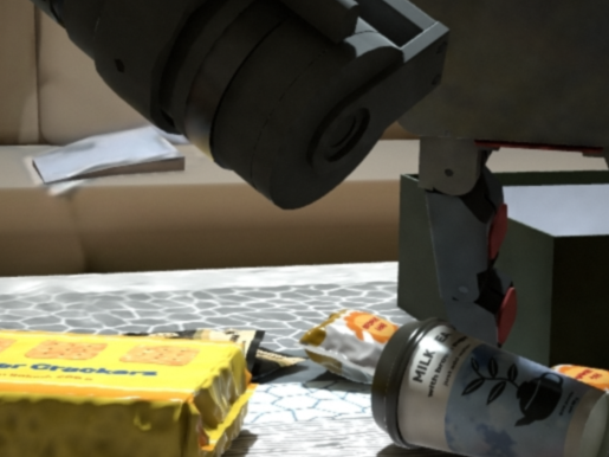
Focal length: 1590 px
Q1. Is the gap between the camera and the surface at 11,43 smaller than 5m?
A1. yes

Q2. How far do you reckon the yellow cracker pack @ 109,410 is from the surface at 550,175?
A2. Around 0.643m.

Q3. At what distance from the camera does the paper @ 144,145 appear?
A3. 2.318m or so.

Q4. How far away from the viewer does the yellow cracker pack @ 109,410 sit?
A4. 0.895m, roughly.

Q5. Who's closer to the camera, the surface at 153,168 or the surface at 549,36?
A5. The closer one is the surface at 549,36.

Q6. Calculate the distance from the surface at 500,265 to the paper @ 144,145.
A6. roughly 1.217m

